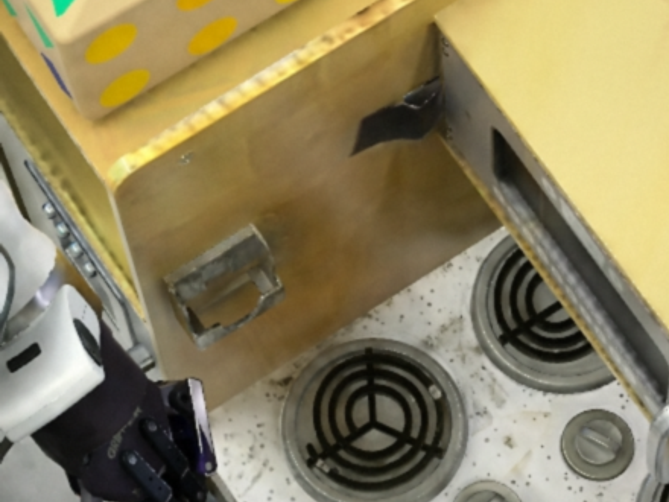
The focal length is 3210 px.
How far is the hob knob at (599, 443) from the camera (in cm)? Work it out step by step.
True span ≈ 3.6 cm
Opposite edges: (599, 418), (599, 467)
Apparent span = 467 - 418 = 49 px
Distance = focal length * true span / apparent span = 3210 * 3.6 / 49 = 235.8 cm
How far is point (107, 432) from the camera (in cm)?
181.2
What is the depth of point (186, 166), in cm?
194.0
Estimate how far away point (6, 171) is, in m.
2.46
